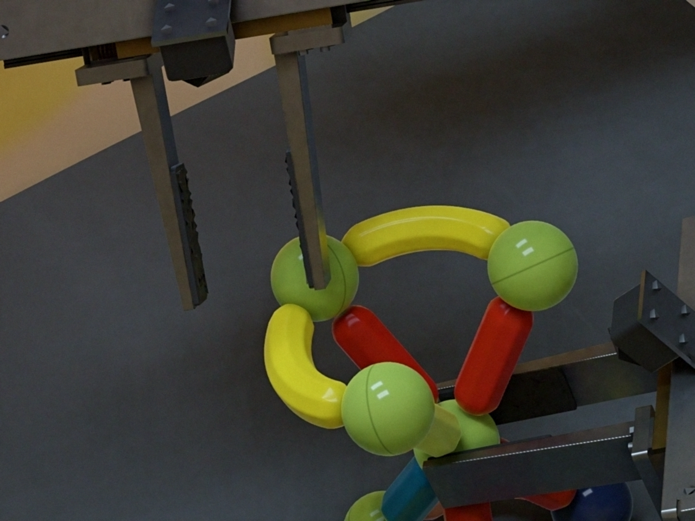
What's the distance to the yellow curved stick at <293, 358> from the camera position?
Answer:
1042 mm
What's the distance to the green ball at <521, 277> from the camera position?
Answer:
1037 mm
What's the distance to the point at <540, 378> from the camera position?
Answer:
1090 mm
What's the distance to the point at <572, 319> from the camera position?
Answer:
1267 mm
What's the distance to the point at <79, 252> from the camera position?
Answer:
1379 mm
